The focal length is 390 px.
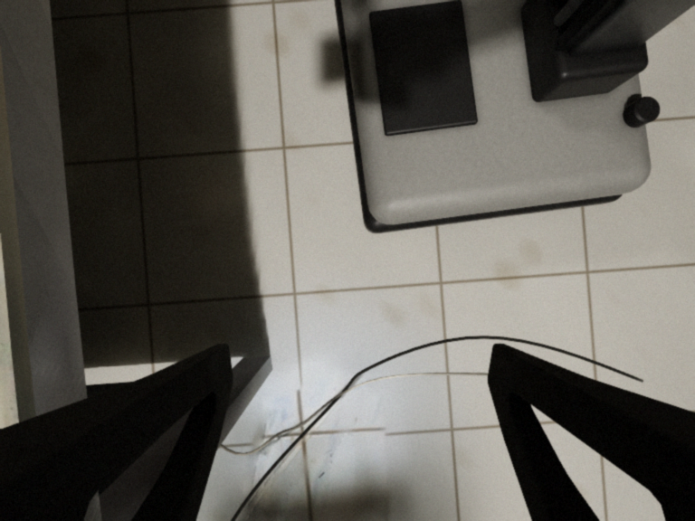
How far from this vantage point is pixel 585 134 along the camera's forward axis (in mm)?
618

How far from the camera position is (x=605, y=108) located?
618 mm

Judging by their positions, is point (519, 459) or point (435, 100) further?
point (435, 100)

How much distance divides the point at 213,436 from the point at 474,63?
67.6 centimetres

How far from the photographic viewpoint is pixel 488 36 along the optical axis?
619 mm

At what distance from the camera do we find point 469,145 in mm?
619

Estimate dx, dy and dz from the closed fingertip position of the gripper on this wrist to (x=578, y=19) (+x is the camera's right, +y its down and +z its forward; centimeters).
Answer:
(28.4, -33.1, 36.5)

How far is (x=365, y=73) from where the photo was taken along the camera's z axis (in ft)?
2.050

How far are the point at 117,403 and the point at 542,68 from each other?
0.681 meters

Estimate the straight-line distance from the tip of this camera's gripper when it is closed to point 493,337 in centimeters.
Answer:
76.2

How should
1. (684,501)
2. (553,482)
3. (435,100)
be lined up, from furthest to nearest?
(435,100) > (553,482) > (684,501)

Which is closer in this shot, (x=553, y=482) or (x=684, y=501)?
(x=684, y=501)

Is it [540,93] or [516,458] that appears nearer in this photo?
[516,458]

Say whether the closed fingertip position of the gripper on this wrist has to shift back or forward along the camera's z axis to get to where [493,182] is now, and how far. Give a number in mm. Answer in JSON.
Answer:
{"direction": "forward", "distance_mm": 502}

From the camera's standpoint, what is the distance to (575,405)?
0.245ft

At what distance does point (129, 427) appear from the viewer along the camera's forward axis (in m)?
0.065

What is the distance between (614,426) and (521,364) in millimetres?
31

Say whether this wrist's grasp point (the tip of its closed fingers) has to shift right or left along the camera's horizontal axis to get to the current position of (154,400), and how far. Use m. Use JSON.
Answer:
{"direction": "left", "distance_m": 0.040}

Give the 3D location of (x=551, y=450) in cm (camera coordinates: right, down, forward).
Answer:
(5.0, 4.7, 9.4)

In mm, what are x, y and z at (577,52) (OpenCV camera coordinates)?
(312, -282, 522)

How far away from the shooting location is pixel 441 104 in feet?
2.008

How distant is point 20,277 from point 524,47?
0.710 m

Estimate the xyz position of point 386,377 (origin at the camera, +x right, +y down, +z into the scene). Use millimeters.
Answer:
(82, 244, 805)

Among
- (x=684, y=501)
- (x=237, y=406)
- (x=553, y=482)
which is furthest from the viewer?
(x=237, y=406)

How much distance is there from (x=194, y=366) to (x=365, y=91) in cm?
61.9

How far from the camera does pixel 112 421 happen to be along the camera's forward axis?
61 millimetres

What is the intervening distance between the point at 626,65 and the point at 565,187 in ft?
0.591
